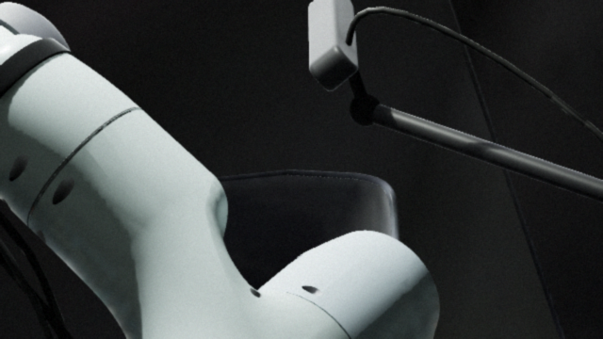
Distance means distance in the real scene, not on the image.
From the spot at (x=387, y=188) to the spot at (x=99, y=102) it is 1.07 metres.
The spot at (x=99, y=102) lies at roughly 1.24 metres from the camera.
The depth of the spot at (x=387, y=188) is 2.29 metres.
